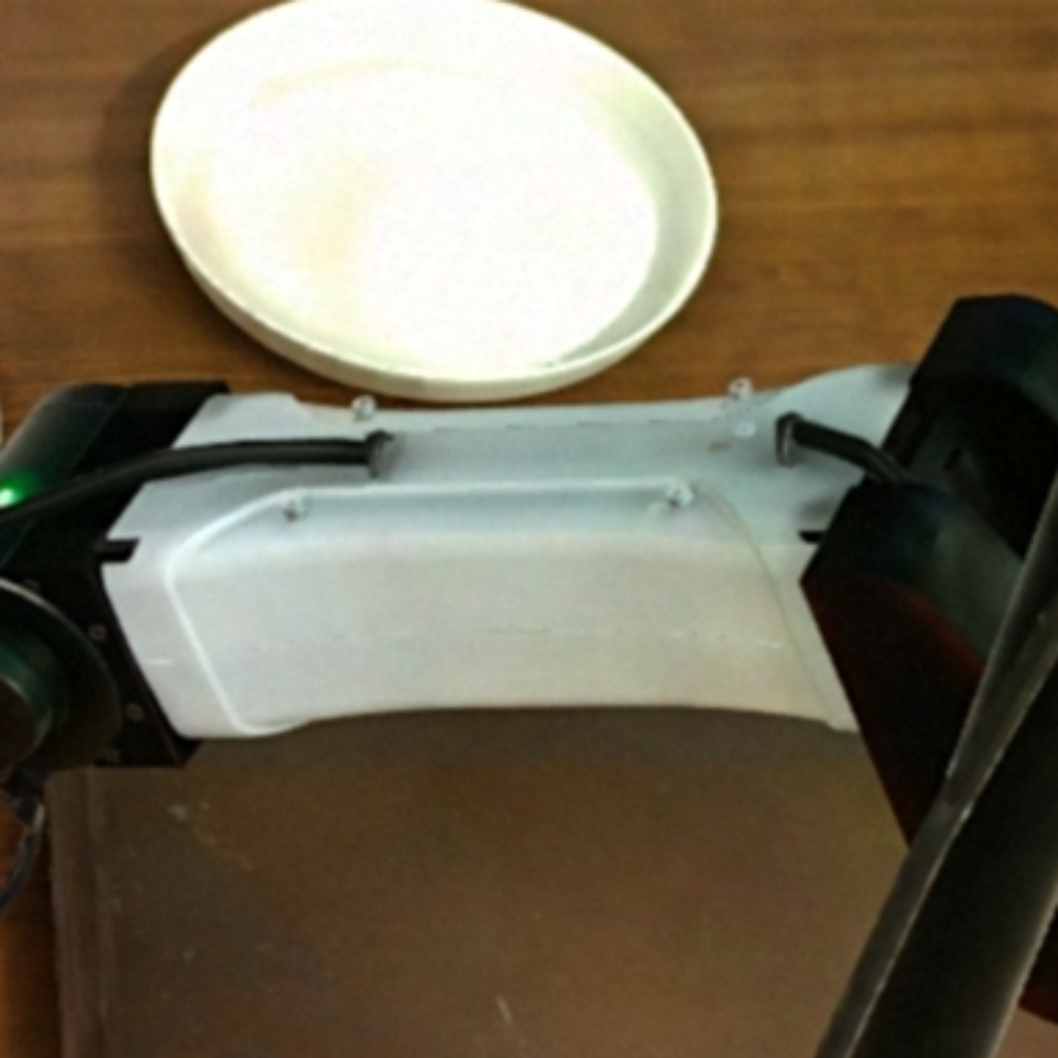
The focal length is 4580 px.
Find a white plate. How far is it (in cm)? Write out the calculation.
Location: (418, 241)
Edges: (155, 194), (712, 194)
Size in the image = 712 − 155 = 557 px
Actual size ≈ 18.3 cm
Depth = focal length × actual size / size in the image = 4580 × 18.3 / 557 = 150.5 cm
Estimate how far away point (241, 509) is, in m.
0.969
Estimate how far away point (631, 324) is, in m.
1.488
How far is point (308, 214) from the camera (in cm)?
149.6
